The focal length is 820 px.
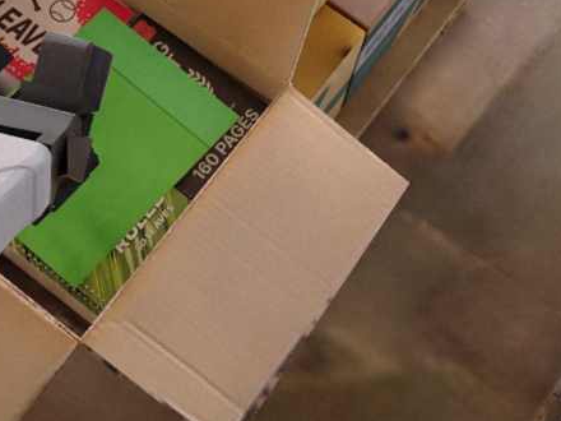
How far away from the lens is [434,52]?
170.1 cm

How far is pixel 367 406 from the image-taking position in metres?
1.469

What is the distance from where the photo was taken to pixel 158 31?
941 mm

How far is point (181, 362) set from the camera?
77.5 cm

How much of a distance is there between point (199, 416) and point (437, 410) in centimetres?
81.2

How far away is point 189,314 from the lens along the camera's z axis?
786 mm

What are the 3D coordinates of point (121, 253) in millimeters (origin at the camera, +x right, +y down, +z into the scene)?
(-166, 45, 856)

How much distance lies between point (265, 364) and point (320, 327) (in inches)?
28.48

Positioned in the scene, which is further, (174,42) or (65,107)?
(174,42)

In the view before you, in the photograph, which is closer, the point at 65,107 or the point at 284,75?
the point at 65,107

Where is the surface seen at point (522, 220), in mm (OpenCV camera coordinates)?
(476, 19, 1601)

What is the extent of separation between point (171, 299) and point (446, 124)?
100.8cm

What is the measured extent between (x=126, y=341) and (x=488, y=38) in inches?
48.01

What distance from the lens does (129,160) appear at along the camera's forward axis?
0.886 metres

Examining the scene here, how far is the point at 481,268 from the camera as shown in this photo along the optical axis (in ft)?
5.132

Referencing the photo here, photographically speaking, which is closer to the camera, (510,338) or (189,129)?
(189,129)

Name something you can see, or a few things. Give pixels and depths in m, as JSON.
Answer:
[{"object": "open cardboard box", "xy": [263, 79], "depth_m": 0.889}]

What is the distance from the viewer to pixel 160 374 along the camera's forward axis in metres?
0.768
